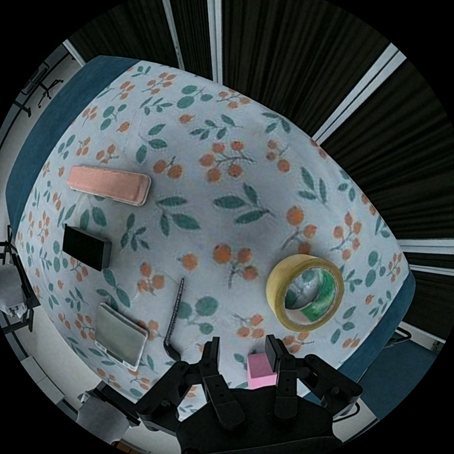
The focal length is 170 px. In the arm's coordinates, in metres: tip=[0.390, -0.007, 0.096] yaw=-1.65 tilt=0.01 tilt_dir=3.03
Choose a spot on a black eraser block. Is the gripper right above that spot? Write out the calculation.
Black eraser block: at (79, 242)
Going straight down, the gripper lands at: (237, 308)
Gap right in the image ~ -0.264 m
Gap up in the image ~ 0.094 m
Image right, in the arm's axes = (cos(yaw), sin(yaw)) = (cos(-1.65), sin(-1.65)) = (-0.079, -0.997)
Image up, in the arm's axes = (-sin(yaw), cos(yaw)) = (0.997, -0.079)
Move = gap right * image right + gap up * image up = -0.264 * (-0.079, -0.997) + 0.094 * (0.997, -0.079) = (0.115, 0.256) m
Target = tip + move = (0.390, -0.007) + (0.115, 0.256) = (0.505, 0.249) m
Distance to move = sqrt(0.115**2 + 0.256**2) = 0.281 m
Lined up (within 0.02 m)? 0.281 >= 0.02, so no
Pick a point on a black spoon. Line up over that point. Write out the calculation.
Black spoon: at (176, 354)
Going straight down, the gripper lands at: (237, 308)
Gap right in the image ~ -0.102 m
Gap up in the image ~ -0.094 m
Image right, in the arm's axes = (cos(yaw), sin(yaw)) = (cos(-1.65), sin(-1.65)) = (-0.079, -0.997)
Image up, in the arm's axes = (-sin(yaw), cos(yaw)) = (0.997, -0.079)
Move = gap right * image right + gap up * image up = -0.102 * (-0.079, -0.997) + (-0.094) * (0.997, -0.079) = (-0.086, 0.109) m
Target = tip + move = (0.390, -0.007) + (-0.086, 0.109) = (0.304, 0.102) m
Distance to move = sqrt((-0.086)**2 + 0.109**2) = 0.139 m
Already lined up (within 0.02 m)? 0.139 >= 0.02, so no
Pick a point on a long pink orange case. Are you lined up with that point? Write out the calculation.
Long pink orange case: at (104, 182)
Going straight down, the gripper lands at: (237, 308)
Gap right in the image ~ -0.216 m
Gap up in the image ~ 0.193 m
Image right, in the arm's axes = (cos(yaw), sin(yaw)) = (cos(-1.65), sin(-1.65)) = (-0.079, -0.997)
Image up, in the arm's axes = (-sin(yaw), cos(yaw)) = (0.997, -0.079)
Move = gap right * image right + gap up * image up = -0.216 * (-0.079, -0.997) + 0.193 * (0.997, -0.079) = (0.209, 0.200) m
Target = tip + move = (0.390, -0.007) + (0.209, 0.200) = (0.599, 0.193) m
Distance to move = sqrt(0.209**2 + 0.200**2) = 0.289 m
Lined up (within 0.02 m)? 0.289 >= 0.02, so no
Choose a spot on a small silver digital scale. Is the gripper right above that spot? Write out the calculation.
Small silver digital scale: at (110, 331)
Going straight down, the gripper lands at: (237, 308)
Gap right in the image ~ -0.224 m
Gap up in the image ~ -0.066 m
Image right, in the arm's axes = (cos(yaw), sin(yaw)) = (cos(-1.65), sin(-1.65)) = (-0.079, -0.997)
Image up, in the arm's axes = (-sin(yaw), cos(yaw)) = (0.997, -0.079)
Move = gap right * image right + gap up * image up = -0.224 * (-0.079, -0.997) + (-0.066) * (0.997, -0.079) = (-0.048, 0.229) m
Target = tip + move = (0.390, -0.007) + (-0.048, 0.229) = (0.342, 0.222) m
Distance to move = sqrt((-0.048)**2 + 0.229**2) = 0.234 m
Lined up (within 0.02 m)? 0.234 >= 0.02, so no
